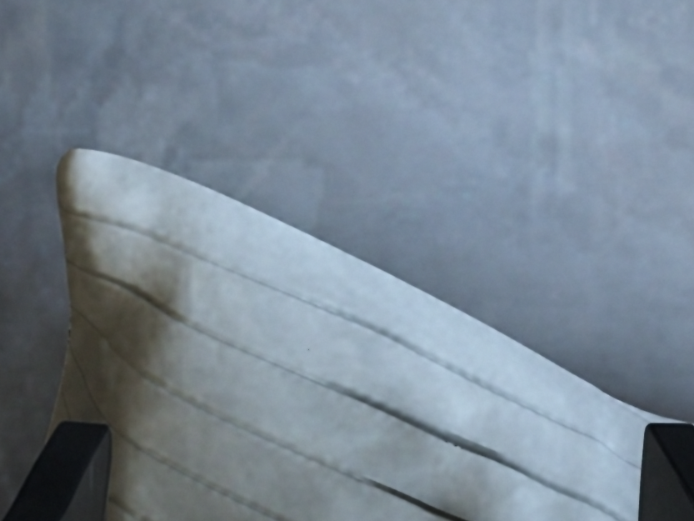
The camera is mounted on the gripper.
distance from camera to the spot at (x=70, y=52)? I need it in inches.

about 11.7 inches

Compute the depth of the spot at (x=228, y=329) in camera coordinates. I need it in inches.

about 7.9 inches

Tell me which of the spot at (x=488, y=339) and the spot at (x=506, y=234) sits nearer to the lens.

the spot at (x=488, y=339)

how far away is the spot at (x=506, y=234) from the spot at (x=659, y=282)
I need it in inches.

about 1.9 inches

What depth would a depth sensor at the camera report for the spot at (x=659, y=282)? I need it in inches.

about 12.7 inches

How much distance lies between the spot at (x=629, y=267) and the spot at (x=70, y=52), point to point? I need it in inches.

about 6.7 inches

